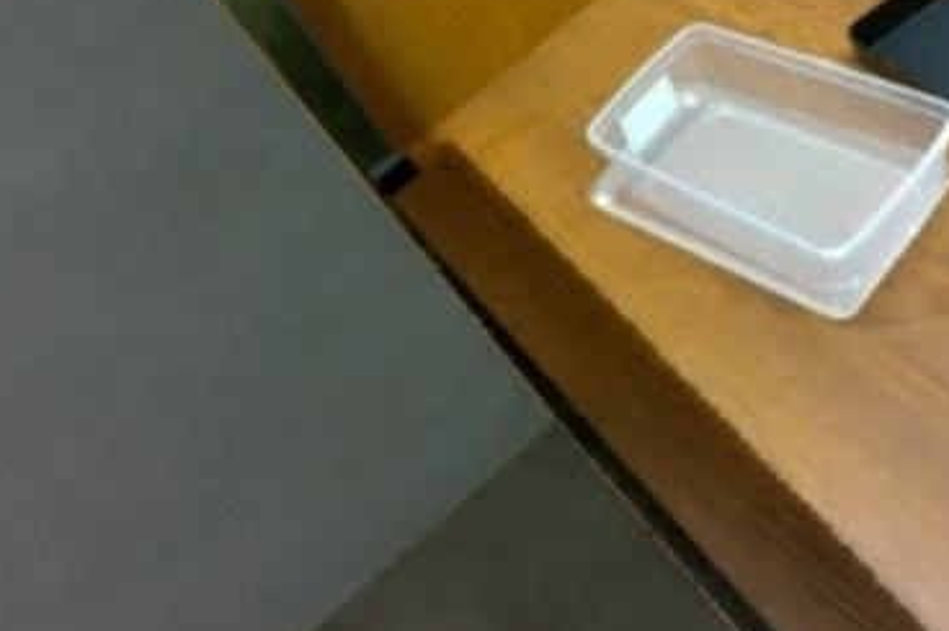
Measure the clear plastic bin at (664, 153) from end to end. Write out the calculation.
Actual span ≈ 32.3 cm
Edge pixels: (639, 72), (922, 218)
Apparent span = √((922 − 639)² + (218 − 72)²) = 318 px
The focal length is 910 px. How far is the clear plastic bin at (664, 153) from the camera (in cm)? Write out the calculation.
Depth = focal length × actual span ÷ apparent span = 910 × 32.3 ÷ 318 = 92.4 cm
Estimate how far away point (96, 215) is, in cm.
105.3
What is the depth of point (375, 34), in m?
1.094
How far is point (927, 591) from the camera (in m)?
0.672
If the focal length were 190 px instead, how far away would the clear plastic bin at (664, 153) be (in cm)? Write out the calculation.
Depth = focal length × actual span ÷ apparent span = 190 × 32.3 ÷ 318 = 19.3 cm
